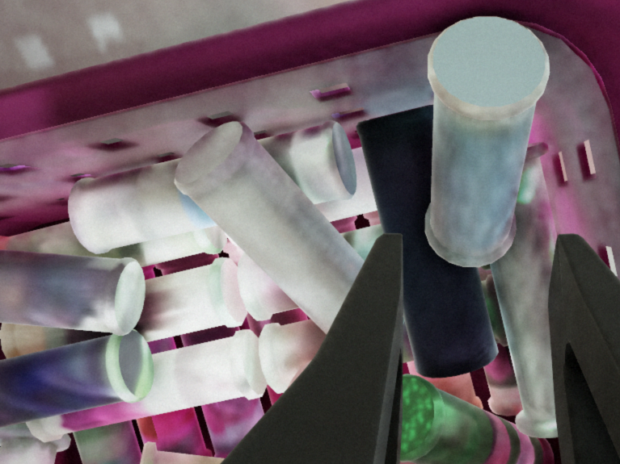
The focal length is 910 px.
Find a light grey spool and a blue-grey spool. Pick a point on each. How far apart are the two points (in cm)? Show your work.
Light grey spool: pixel (309, 270), depth ≈ 16.8 cm
Blue-grey spool: pixel (476, 197), depth ≈ 14.3 cm
Offset across the image ≈ 3.2 cm
Depth offset = 16.8 - 14.3 = 2.5 cm
Straight-line distance = sqrt(offset across the image^2 + depth offset^2) = sqrt(3.2^2 + 2.5^2) = 4.1 cm
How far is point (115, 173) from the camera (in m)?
0.188
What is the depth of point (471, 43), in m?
0.126
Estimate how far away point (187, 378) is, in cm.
20.1
